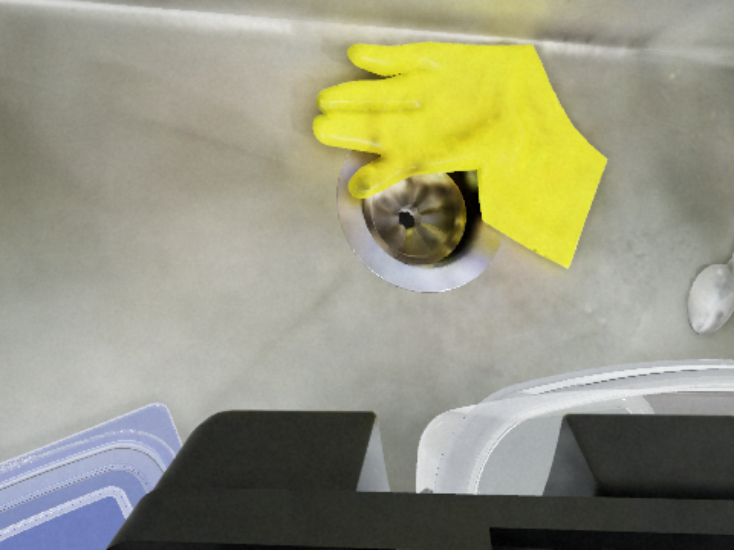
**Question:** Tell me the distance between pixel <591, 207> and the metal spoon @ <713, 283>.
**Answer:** around 0.114 meters

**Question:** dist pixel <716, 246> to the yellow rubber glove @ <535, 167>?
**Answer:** around 0.173 meters

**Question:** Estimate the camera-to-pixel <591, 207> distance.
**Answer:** around 0.332 meters

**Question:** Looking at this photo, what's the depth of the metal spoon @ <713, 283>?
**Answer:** around 0.333 meters

